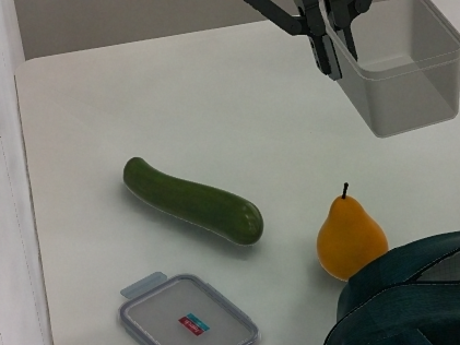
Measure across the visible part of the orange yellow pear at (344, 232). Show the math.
Real size: about 6.2 cm
Edge pixels: (316, 254), (369, 215)
Size in the image = sqrt((369 - 316)^2 + (254 - 215)^2) = 66 px
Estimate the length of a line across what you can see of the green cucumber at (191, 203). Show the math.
Real size: about 4.0 cm
Edge pixels: (184, 220), (201, 183)
Size in the image = sqrt((201 - 184)^2 + (220 - 183)^2) = 41 px
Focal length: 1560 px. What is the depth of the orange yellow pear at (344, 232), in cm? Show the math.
Depth = focal length * real size / size in the image = 1560 * 6.2 / 66 = 146.5 cm
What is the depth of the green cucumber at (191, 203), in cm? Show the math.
Depth = focal length * real size / size in the image = 1560 * 4.0 / 41 = 152.2 cm
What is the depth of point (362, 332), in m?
1.168
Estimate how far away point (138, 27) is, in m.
3.020
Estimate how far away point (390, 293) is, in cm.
119.0
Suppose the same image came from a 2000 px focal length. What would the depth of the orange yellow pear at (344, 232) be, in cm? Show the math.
Depth = focal length * real size / size in the image = 2000 * 6.2 / 66 = 187.9 cm
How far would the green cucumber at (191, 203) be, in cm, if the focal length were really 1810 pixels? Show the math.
Depth = focal length * real size / size in the image = 1810 * 4.0 / 41 = 176.6 cm
